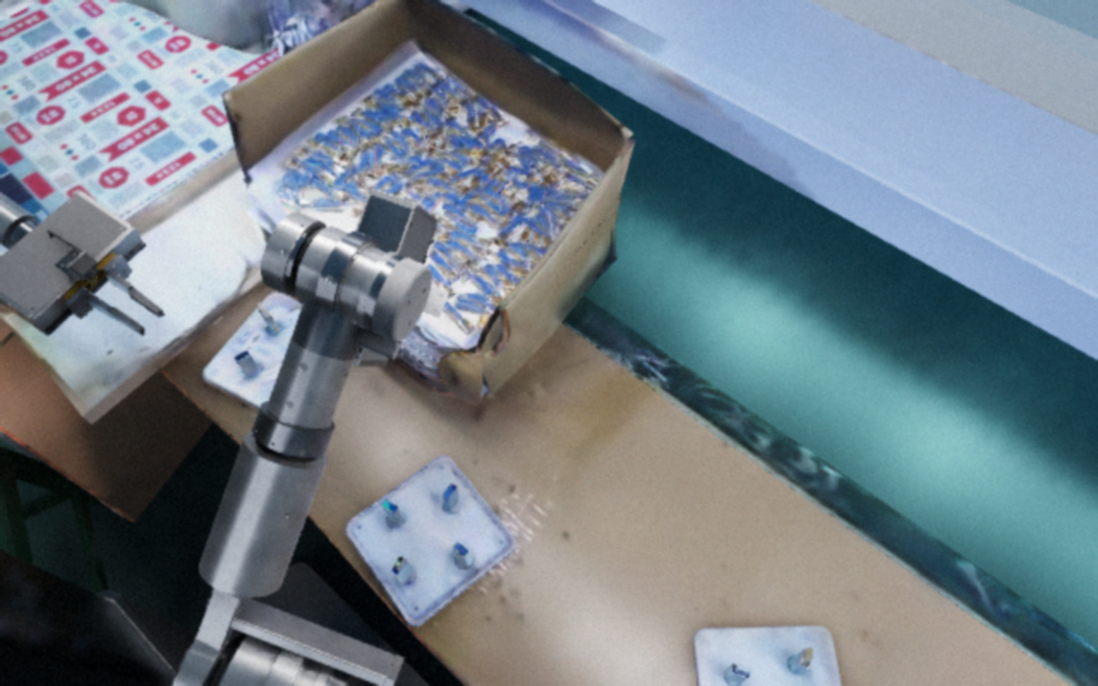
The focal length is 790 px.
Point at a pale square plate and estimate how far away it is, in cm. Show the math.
Location: (436, 511)
Edges: (377, 578), (483, 499)
Size in pixels = √((483 − 377)² + (578 − 499)²) = 132 px
Actual size ≈ 14.6 cm
Depth = focal length × actual size ÷ size in pixels = 790 × 14.6 ÷ 132 = 87.4 cm
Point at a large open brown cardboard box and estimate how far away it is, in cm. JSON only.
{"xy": [532, 83], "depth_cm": 98.8}
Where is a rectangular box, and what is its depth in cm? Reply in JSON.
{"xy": [129, 383], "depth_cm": 99.1}
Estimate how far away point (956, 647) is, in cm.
84.0
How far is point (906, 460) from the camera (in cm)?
96.5
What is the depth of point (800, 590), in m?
0.871
